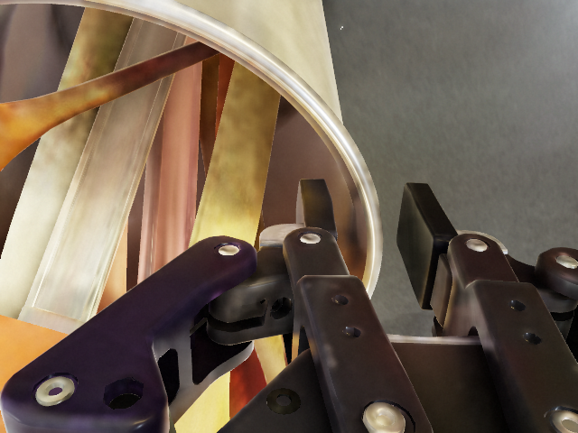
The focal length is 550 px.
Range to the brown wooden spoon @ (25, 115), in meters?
0.139 meters
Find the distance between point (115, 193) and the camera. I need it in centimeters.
17.8 centimeters
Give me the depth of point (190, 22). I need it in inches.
4.1 inches
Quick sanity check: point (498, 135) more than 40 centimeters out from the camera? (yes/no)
no
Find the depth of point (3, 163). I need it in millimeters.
136 millimeters
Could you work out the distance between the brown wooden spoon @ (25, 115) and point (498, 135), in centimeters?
24.6 centimeters
